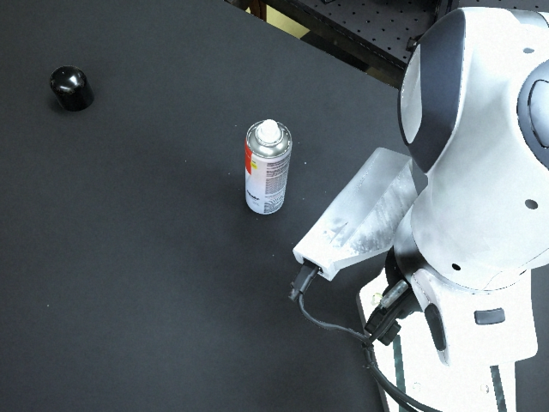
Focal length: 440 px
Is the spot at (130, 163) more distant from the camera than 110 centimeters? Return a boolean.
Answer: false
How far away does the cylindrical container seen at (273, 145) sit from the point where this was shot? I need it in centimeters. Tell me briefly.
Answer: Depth: 46.8 centimeters.
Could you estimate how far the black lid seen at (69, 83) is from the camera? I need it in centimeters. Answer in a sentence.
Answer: That's 62.0 centimeters.
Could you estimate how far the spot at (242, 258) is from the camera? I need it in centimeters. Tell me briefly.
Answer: 56.8 centimeters, roughly.
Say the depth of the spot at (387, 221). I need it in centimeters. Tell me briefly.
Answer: Around 36.1 centimeters.
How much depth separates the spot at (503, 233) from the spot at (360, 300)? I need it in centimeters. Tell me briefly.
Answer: Roughly 30.2 centimeters farther from the camera.
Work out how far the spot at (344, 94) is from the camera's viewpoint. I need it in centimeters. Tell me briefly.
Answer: Estimated at 70.0 centimeters.
